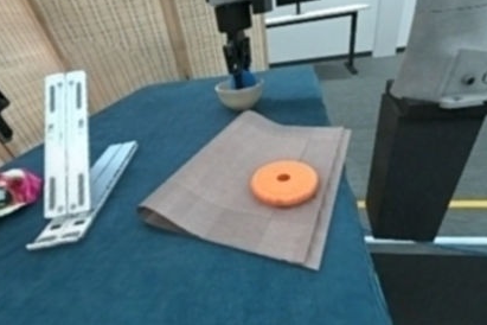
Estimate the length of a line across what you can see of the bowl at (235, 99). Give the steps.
Physical size ≈ 10.1 cm
Opposite edges: (219, 96), (261, 92)
Apparent size = √((261 - 219)² + (96 - 92)²) = 42 px
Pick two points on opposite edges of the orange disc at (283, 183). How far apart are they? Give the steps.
Physical size ≈ 8.3 cm
Opposite edges: (251, 183), (317, 183)
Apparent size = 317 - 251 = 66 px
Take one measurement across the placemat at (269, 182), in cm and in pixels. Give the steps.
Physical size ≈ 20.9 cm
Opposite edges: (186, 162), (335, 199)
Apparent size = √((335 - 186)² + (199 - 162)²) = 154 px
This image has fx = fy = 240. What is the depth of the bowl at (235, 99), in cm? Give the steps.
Depth = focal length × physical size / apparent size = 240 × 10.1 / 42 = 57.7 cm
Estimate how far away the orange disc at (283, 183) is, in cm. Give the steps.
Depth = focal length × physical size / apparent size = 240 × 8.3 / 66 = 30.2 cm
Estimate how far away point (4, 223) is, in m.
0.352
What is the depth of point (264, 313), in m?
0.198
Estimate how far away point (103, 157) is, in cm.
46.8
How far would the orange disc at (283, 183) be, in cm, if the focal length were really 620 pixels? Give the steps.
Depth = focal length × physical size / apparent size = 620 × 8.3 / 66 = 78.0 cm
